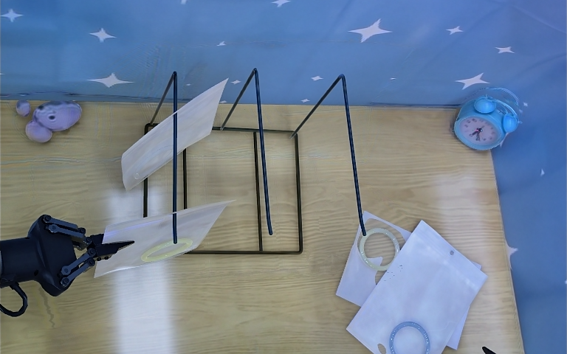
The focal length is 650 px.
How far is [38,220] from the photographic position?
0.751 meters

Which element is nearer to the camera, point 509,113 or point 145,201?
point 145,201

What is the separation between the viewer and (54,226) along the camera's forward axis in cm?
75.4

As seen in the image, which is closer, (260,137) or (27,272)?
(27,272)

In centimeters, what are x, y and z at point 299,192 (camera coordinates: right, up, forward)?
(2.7, -2.6, 111.3)

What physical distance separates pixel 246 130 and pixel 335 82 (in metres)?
0.264

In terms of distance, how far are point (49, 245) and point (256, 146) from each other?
446 millimetres

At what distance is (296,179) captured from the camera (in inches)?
44.11

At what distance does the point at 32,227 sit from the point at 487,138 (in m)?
0.821

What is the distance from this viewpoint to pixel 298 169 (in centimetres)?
112.3

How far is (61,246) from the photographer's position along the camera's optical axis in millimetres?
755

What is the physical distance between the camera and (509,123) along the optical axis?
116.3 centimetres

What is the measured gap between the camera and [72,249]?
2.502 ft

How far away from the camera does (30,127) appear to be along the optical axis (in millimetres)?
999

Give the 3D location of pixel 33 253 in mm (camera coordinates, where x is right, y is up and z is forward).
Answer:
(-275, -84, 717)

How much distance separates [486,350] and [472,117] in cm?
45.1

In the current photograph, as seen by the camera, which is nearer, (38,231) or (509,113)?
(38,231)
